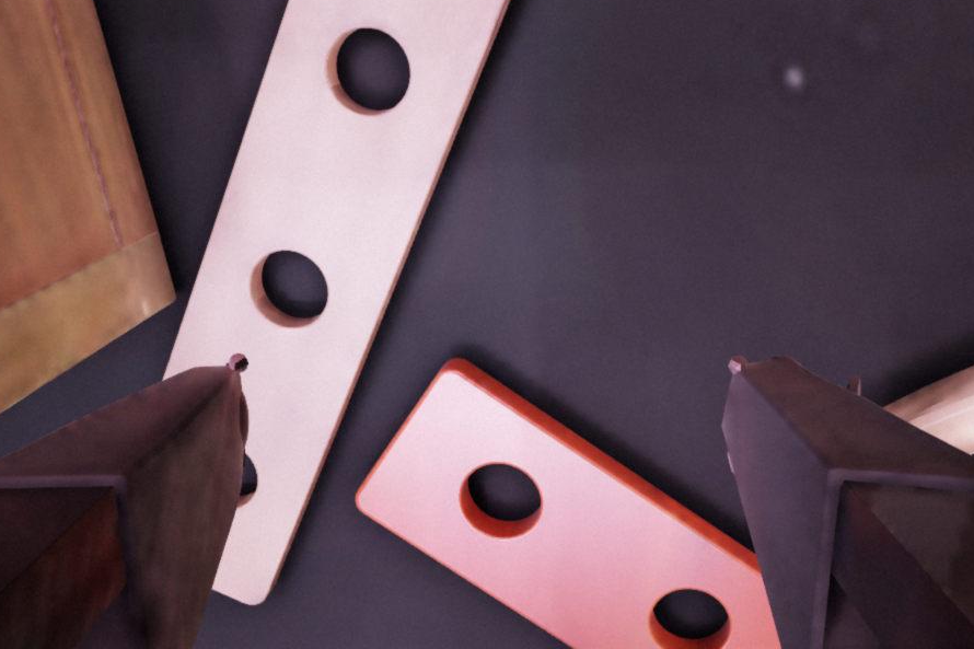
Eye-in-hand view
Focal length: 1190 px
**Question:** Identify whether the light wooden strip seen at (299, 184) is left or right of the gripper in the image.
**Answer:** left

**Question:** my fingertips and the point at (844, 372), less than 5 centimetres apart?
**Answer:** no

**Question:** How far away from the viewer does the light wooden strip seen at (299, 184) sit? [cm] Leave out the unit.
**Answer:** 17.8

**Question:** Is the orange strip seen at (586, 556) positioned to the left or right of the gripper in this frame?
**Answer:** right

